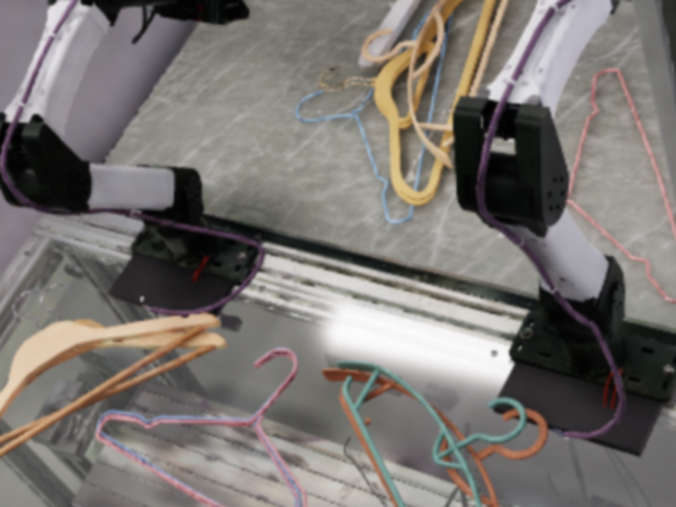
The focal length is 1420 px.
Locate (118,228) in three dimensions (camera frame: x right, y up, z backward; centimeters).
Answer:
(-32.6, 3.7, -209.1)

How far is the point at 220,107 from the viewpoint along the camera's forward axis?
85.53 inches

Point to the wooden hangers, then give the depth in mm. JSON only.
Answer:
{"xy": [35, 353], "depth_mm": 1946}

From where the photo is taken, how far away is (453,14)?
212.4 centimetres

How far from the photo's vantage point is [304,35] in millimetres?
2206

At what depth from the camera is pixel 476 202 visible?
1387 mm

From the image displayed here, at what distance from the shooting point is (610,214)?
1.814m

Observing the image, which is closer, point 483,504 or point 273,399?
point 483,504

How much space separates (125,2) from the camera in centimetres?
177.9

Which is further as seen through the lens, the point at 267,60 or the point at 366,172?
the point at 267,60

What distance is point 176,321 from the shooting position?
1.900 meters

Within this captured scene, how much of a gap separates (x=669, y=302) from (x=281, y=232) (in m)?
0.553

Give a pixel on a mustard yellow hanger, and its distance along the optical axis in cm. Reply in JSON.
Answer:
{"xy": [399, 60], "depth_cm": 207.3}

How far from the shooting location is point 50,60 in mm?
1665

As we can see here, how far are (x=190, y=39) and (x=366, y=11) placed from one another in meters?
0.301

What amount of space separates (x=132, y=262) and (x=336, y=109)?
14.74 inches

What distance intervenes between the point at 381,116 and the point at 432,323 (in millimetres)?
380

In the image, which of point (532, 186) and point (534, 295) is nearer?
point (532, 186)

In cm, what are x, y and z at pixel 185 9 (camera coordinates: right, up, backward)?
(-20.1, 32.2, -185.7)
